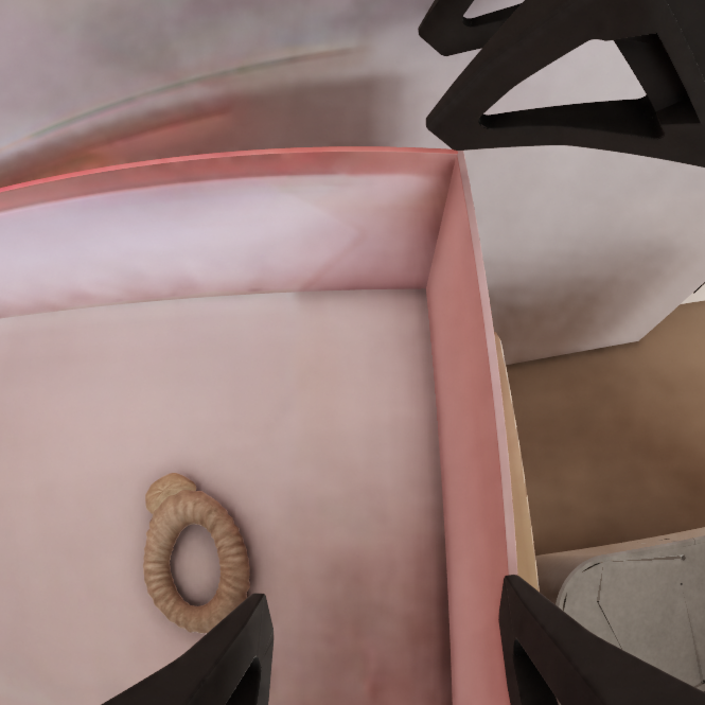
Distance of the tan ridged ring at (183, 507) relative to the spot at pixel (543, 495) (mm)? Digits only. Answer: 560
What distance separates the spot at pixel (303, 144) from the spot at pixel (12, 452) (mm)? Digits only. Answer: 251
Tell me how far it is between the spot at pixel (504, 459) and the spot at pixel (640, 90). Use mm. Digits only. Answer: 256
Distance of the tan ridged ring at (183, 507) from the lens (mm)? Digits only. Answer: 237
Which one's further back, the spot at pixel (543, 495) or the spot at pixel (12, 452)? Answer: spot at pixel (543, 495)
What distance separates the spot at pixel (303, 144) from the camera (mm)? Digits only. Answer: 275
Tell me if the spot at pixel (640, 90) is nearer to the camera than 100 mm. Answer: Nope
